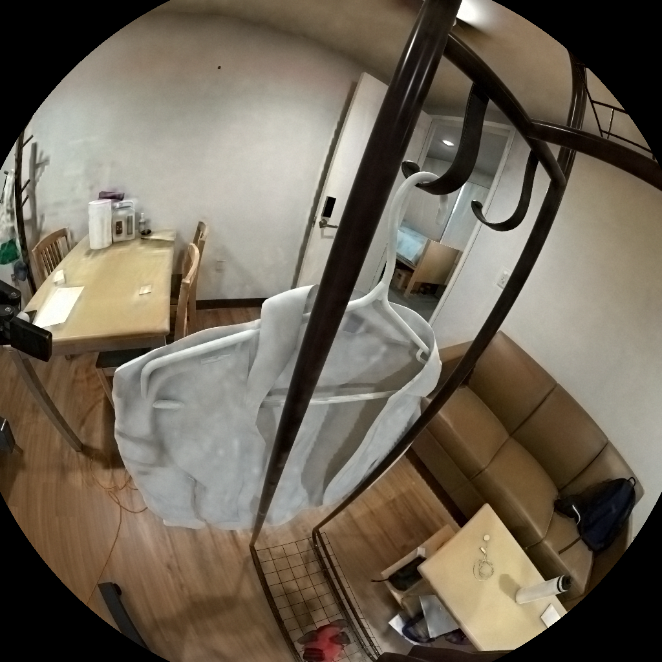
the backpack at 557,502 distance to camera	80.3 cm
the clothes rack at 399,103 distance from viewpoint	7.8 cm
the point at 390,150 z distance from camera	9.2 cm
range the backpack at 557,502 to the point at 473,135	181.2 cm
d(the clothes rack at 399,103, the point at 454,496)	167.2 cm
d(the point at 390,150, the point at 500,102)	10.4 cm
distant one of the point at 476,569, the point at 500,102	the point at 476,569
